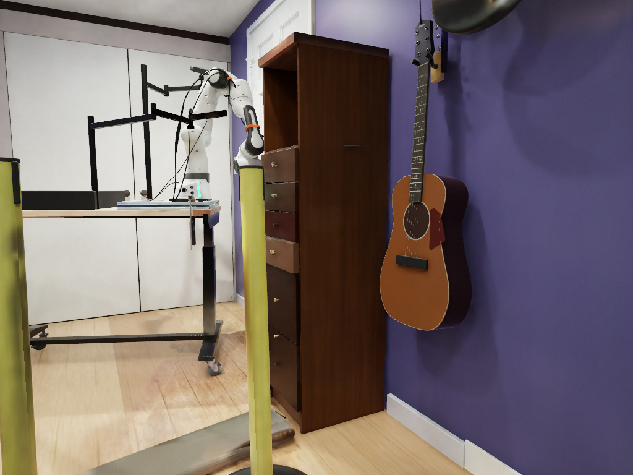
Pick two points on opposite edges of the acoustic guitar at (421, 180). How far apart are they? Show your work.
Actual span ≈ 99.2 cm
Endpoints: (416, 27), (427, 330)
Apparent span = √((427 - 416)² + (330 - 27)²) = 303 px
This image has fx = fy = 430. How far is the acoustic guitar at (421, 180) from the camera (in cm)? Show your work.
Distance from the camera = focal length × actual span / apparent span = 430 × 99.2 / 303 = 140.8 cm
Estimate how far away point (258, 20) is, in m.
2.890
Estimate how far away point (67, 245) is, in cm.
311.2
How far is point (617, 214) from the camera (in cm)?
101.2
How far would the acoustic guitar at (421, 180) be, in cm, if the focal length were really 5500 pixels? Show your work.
Distance from the camera = focal length × actual span / apparent span = 5500 × 99.2 / 303 = 1800.7 cm
